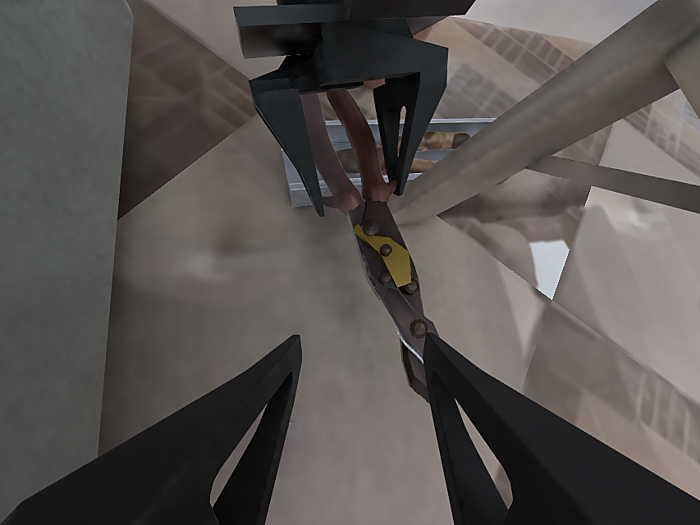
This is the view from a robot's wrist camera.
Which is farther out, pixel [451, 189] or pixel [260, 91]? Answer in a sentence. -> Pixel [451, 189] is the more distant one.
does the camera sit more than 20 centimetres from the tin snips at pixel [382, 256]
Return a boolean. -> False
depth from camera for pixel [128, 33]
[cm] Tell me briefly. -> About 21.5 centimetres.
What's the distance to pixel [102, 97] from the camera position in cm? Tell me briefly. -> Looks like 17.6 centimetres.
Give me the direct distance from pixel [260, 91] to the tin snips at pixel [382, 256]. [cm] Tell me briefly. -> Close to 11.0 centimetres.
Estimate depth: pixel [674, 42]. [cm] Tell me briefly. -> 9.3 centimetres, roughly.
